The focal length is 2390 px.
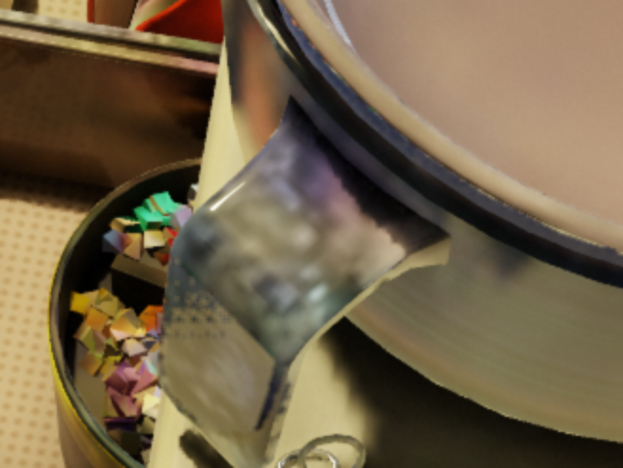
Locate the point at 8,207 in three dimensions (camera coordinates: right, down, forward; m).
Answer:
(-0.067, -0.006, 0.530)

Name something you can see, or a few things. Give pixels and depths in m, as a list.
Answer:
- cup [311,162]: 0.249 m

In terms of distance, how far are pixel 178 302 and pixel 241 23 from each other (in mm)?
31

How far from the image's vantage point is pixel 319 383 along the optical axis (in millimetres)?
284

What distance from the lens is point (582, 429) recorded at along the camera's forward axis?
0.275 meters

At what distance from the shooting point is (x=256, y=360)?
24.9 cm

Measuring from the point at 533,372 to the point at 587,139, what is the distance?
2.9 cm

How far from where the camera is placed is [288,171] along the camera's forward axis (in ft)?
0.817

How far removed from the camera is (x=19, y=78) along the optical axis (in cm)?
50.9

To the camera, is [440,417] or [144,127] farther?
[144,127]

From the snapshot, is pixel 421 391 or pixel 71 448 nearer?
pixel 421 391

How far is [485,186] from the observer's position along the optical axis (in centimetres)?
23.1

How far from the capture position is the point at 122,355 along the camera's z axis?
0.470 meters

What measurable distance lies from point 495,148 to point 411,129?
0.040 metres

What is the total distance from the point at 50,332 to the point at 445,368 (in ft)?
0.667

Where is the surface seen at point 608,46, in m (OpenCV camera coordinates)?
(0.035, -0.022, 0.279)

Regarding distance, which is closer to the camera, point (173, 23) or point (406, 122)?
point (406, 122)

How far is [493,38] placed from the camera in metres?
0.278
